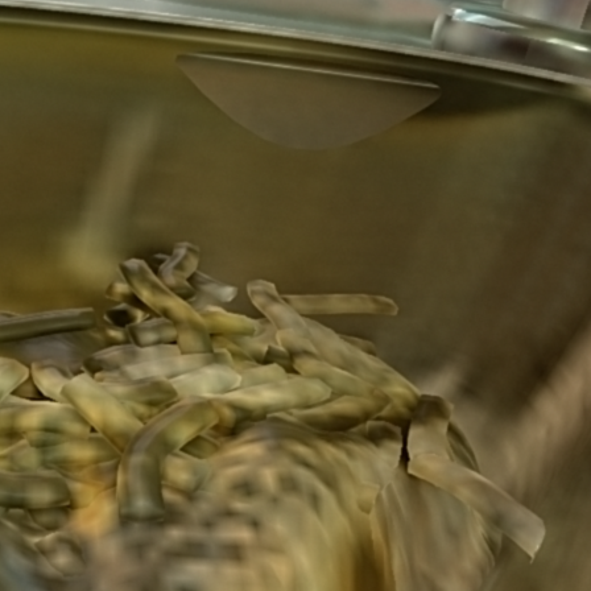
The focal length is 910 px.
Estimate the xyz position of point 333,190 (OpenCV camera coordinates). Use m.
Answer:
(0.006, -0.018, 0.160)

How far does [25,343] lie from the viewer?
4.59 inches

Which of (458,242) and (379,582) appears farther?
(458,242)

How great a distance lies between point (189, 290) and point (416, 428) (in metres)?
0.038

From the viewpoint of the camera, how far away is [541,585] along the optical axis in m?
0.092

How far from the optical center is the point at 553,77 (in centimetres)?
16.0

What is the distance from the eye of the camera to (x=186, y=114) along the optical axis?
147 mm

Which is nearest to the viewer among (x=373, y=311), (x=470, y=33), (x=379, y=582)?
(x=379, y=582)

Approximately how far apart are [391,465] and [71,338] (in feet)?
0.147

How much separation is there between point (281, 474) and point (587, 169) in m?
0.088

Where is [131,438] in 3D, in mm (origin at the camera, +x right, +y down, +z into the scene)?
(-17, 15, 94)

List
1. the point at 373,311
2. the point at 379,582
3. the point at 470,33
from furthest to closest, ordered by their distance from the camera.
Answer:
the point at 470,33 → the point at 373,311 → the point at 379,582

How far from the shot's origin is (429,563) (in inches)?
4.69

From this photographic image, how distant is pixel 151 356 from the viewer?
0.115 meters

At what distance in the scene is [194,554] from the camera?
86 mm

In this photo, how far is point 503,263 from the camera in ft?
0.536

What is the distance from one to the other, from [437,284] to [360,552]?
74mm

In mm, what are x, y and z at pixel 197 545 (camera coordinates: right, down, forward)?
(-9, 23, 86)

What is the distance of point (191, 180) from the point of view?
151 millimetres

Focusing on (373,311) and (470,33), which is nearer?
(373,311)

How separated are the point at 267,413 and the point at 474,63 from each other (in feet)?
0.269

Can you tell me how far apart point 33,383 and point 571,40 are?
0.115 m
